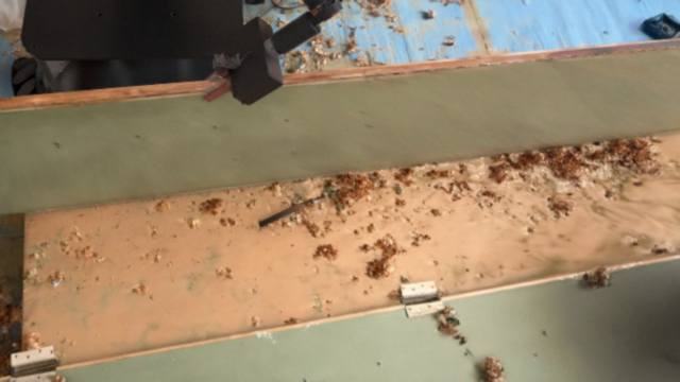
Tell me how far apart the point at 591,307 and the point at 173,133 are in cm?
107.5

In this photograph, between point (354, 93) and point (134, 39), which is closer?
point (354, 93)

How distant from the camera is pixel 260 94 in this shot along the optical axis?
109.2 cm

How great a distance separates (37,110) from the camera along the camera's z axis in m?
1.090

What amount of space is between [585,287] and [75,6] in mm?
1493

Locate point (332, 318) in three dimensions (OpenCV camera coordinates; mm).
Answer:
(-18, 297, 1358)

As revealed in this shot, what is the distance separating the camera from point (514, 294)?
56.56 inches

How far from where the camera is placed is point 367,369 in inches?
51.74

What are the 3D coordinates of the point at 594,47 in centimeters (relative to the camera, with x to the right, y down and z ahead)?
(57.2, -32.4, 131.7)

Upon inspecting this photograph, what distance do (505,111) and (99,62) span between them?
1128 millimetres

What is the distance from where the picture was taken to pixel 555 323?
1.415 meters

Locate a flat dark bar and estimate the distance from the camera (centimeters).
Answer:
[274,218], 147.2 centimeters

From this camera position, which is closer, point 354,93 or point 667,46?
point 354,93

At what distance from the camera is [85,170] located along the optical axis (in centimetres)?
130.3

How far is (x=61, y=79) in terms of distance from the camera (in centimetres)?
162.5

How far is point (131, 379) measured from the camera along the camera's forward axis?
124.7cm

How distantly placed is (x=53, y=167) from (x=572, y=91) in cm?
121.3

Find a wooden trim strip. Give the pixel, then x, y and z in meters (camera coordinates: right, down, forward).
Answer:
(445, 66), at (0.222, -0.262, 1.231)
